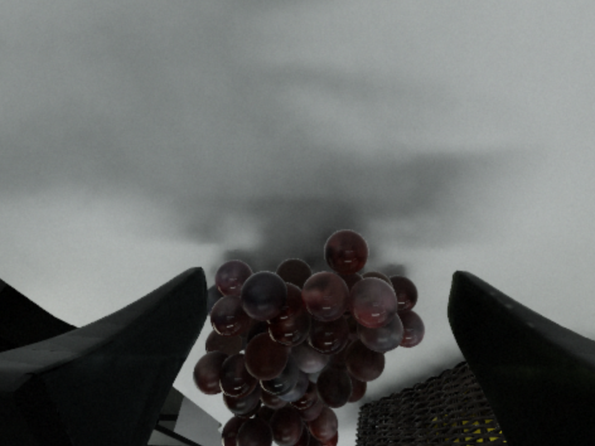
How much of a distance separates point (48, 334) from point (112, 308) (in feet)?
0.98

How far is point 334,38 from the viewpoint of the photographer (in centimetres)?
8.6

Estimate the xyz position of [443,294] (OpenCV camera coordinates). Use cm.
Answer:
(8.7, 4.2, 17.8)

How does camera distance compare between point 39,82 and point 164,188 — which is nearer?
point 39,82

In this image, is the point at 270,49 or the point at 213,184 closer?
the point at 270,49

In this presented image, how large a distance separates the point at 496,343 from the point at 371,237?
68mm

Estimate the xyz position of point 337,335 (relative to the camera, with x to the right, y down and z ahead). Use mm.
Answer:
(16, 45, 122)

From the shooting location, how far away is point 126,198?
0.452 feet

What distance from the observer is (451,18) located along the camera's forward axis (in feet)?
0.26

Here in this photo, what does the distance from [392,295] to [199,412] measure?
996 millimetres

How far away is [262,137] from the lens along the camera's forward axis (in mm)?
111

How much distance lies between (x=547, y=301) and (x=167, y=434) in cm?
54.7

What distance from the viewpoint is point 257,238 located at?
0.15 m

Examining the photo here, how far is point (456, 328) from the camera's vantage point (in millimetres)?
112

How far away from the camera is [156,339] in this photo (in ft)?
0.30

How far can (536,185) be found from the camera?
11.8 centimetres

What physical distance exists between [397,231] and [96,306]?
21.0cm

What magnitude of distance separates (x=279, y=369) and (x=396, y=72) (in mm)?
114

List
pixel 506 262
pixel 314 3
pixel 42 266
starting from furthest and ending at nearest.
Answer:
pixel 42 266 > pixel 506 262 > pixel 314 3

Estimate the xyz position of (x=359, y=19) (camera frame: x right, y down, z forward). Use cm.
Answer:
(1.7, -5.6, 8.2)

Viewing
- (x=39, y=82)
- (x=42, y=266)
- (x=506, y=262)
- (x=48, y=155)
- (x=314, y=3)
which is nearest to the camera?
(x=314, y=3)

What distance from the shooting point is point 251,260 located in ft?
0.54

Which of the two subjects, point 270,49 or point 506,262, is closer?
point 270,49
